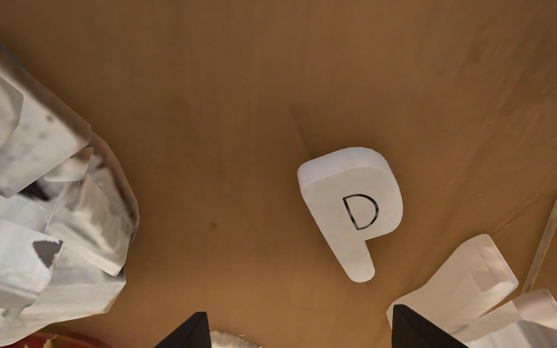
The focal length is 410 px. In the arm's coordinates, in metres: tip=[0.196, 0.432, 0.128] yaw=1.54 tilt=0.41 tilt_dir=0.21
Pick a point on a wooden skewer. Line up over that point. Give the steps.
Wooden skewer: at (530, 278)
Going straight down, the gripper lands at: (281, 209)
Error right in the picture ~ 0.113 m
Error up in the picture ~ -0.065 m
Picture right, in the arm's axes = (cos(yaw), sin(yaw)) = (cos(1.54), sin(1.54)) = (0.031, 1.000)
Picture up, in the arm's axes = (-sin(yaw), cos(yaw)) = (-1.000, 0.031)
Move = error right * picture right + error up * picture up = 0.113 * (0.031, 1.000) + (-0.065) * (-1.000, 0.031) = (0.069, 0.111) m
Target = tip + move = (0.196, 0.432) + (0.069, 0.111) = (0.265, 0.543) m
Length of the move = sqrt(0.069**2 + 0.111**2) = 0.131 m
Already lined up (within 0.02 m)? 0.131 >= 0.02, so no
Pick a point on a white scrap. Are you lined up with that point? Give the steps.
White scrap: at (86, 221)
Going straight down, the gripper lands at: (281, 209)
Error right in the picture ~ -0.054 m
Error up in the picture ~ 0.026 m (as if seen from straight overhead; perspective puts the point's pixel below the landing spot)
Picture right, in the arm's axes = (cos(yaw), sin(yaw)) = (cos(1.54), sin(1.54)) = (0.031, 1.000)
Picture up, in the arm's axes = (-sin(yaw), cos(yaw)) = (-1.000, 0.031)
Move = error right * picture right + error up * picture up = -0.054 * (0.031, 1.000) + 0.026 * (-1.000, 0.031) = (-0.028, -0.053) m
Target = tip + move = (0.196, 0.432) + (-0.028, -0.053) = (0.168, 0.379) m
Length of the move = sqrt((-0.028)**2 + (-0.053)**2) = 0.060 m
Lined up (within 0.02 m)? 0.060 >= 0.02, so no
